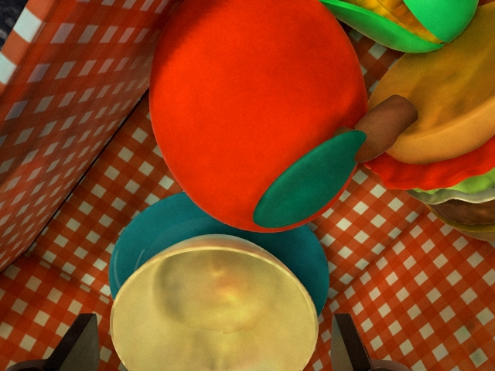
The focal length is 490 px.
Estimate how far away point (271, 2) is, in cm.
14.0
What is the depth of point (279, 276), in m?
0.21
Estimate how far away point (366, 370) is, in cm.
14.6
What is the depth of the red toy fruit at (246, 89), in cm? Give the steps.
True size: about 7.4 cm
Edge pixels: (176, 10), (341, 195)
Apparent size = sqrt((341 - 176)^2 + (195 - 10)^2) = 248 px
Distance = focal length * true size / apparent size = 490 * 7.4 / 248 = 14.6 cm
